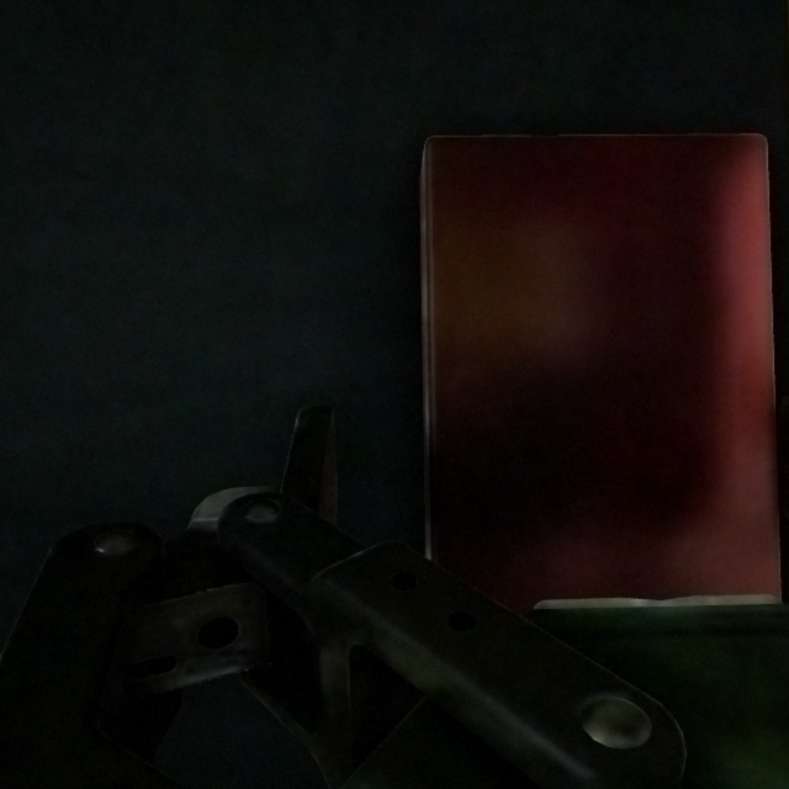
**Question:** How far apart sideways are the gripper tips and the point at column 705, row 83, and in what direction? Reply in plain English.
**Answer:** I'd say 39mm to the right.

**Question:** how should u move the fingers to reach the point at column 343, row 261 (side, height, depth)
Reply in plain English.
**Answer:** The point at column 343, row 261 is 42mm to the left, 27mm up and 24mm forward.

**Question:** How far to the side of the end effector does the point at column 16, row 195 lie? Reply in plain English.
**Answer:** 112mm to the left, approximately.

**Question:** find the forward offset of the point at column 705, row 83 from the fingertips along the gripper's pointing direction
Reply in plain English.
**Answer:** 41mm or so.

